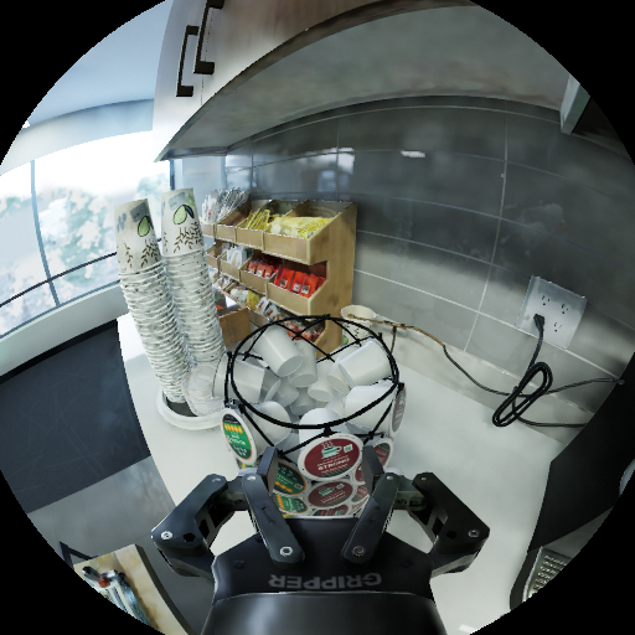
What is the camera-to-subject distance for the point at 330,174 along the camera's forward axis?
56.0 cm

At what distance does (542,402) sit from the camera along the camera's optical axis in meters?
0.342

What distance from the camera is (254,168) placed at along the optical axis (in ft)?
2.487

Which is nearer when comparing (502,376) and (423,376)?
(502,376)

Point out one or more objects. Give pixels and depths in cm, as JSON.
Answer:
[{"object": "coffee pod rack", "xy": [337, 422], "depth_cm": 15.0}, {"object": "wooden rack", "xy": [331, 262], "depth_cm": 52.1}]

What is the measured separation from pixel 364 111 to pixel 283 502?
2.372 feet

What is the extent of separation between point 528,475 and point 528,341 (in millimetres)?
278

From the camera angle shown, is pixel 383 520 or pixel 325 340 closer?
pixel 383 520

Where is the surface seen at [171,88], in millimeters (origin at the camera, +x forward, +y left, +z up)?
(376, 416, 654)

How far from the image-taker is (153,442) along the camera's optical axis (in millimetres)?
367

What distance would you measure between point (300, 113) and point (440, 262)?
54.4 cm

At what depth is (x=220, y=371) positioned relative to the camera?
8.08 inches

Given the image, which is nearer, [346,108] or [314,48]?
[314,48]

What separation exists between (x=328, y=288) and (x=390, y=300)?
16.3cm

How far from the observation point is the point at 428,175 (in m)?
0.397

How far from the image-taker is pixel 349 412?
198mm

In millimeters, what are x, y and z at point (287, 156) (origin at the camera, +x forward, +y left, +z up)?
(635, 94, 499)

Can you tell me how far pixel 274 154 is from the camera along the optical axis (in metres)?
0.666
